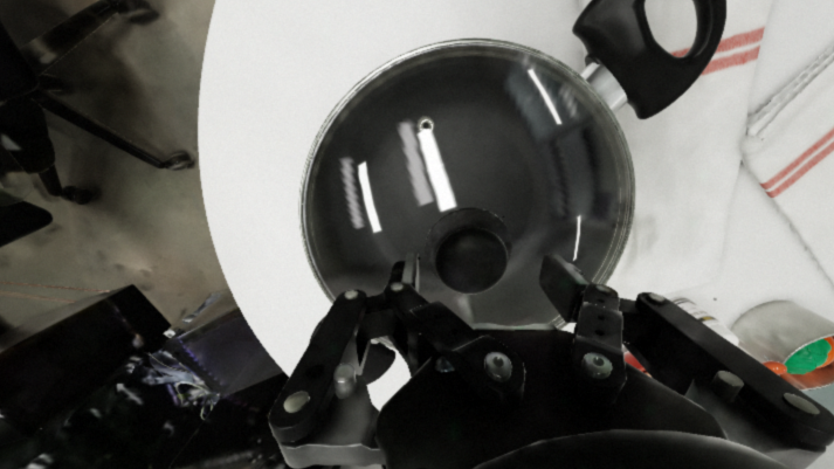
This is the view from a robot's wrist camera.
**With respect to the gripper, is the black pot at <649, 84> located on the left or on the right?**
right

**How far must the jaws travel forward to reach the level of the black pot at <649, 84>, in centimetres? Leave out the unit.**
4.4

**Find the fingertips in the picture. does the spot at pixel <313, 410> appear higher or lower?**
lower

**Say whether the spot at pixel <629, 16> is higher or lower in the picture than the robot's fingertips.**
higher

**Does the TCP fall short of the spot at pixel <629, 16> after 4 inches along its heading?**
no

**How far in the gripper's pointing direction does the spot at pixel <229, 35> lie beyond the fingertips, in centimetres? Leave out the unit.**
15.3

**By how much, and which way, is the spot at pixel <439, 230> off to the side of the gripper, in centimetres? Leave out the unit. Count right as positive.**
-2.3

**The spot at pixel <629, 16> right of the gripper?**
yes

